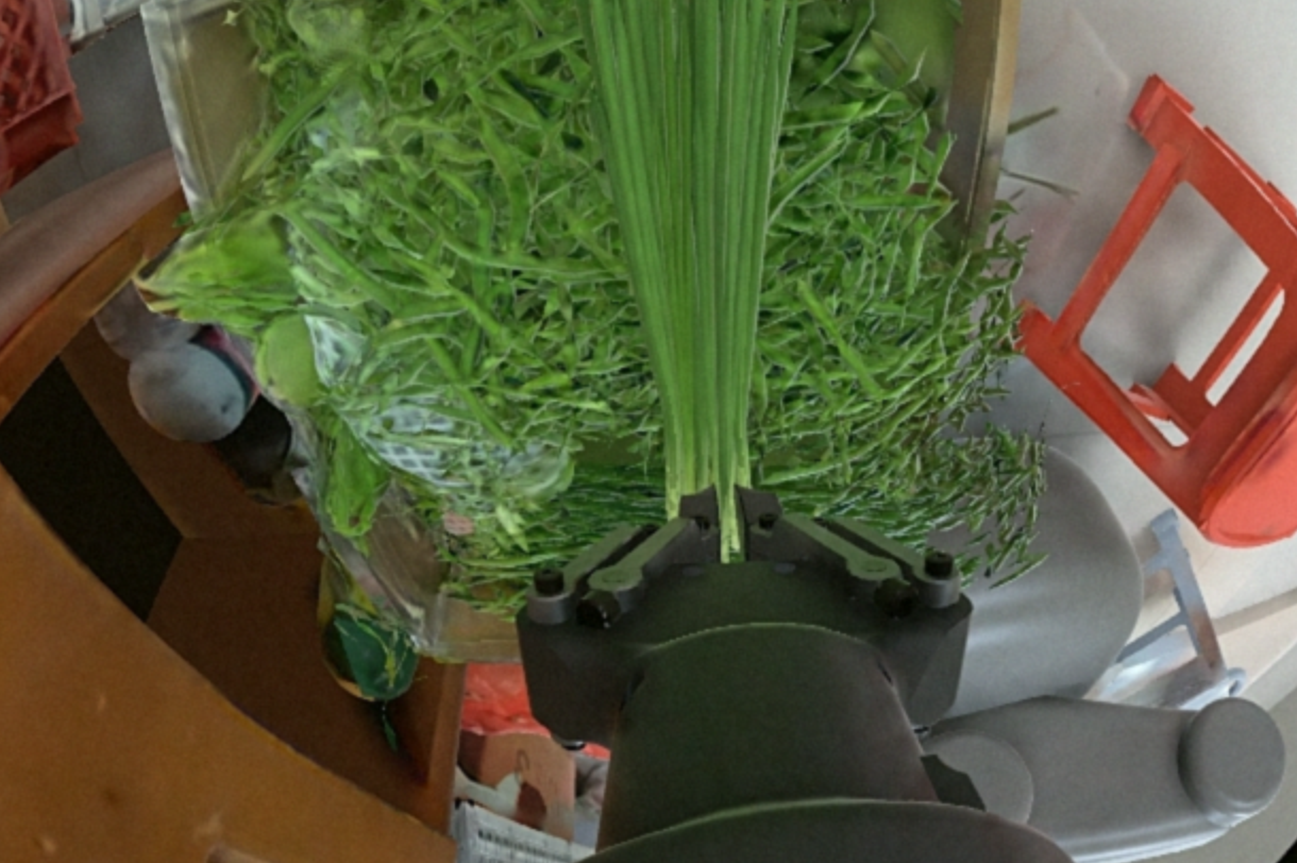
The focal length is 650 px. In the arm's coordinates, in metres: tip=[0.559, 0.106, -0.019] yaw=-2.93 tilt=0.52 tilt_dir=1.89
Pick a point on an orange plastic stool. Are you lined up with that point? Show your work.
Orange plastic stool: pixel (1289, 419)
Spot straight below the gripper: (718, 448)
Error right in the image ≈ 0.382 m
Error up in the image ≈ -0.031 m, after correcting for the viewing angle (in raw pixels, the point is above the landing spot)
Image right, in the arm's axes = (cos(yaw), sin(yaw)) = (cos(-2.93), sin(-2.93)) = (-0.978, -0.210)
Image up, in the arm's axes = (-sin(yaw), cos(yaw)) = (0.210, -0.978)
Move = error right * image right + error up * image up = 0.382 * (-0.978, -0.210) + (-0.031) * (0.210, -0.978) = (-0.380, -0.050) m
New position = tip + move = (0.559, 0.106) + (-0.380, -0.050) = (0.179, 0.056) m
Length of the move = sqrt((-0.380)^2 + (-0.050)^2) = 0.383 m
Lined up (within 0.02 m)? 0.383 >= 0.02, so no
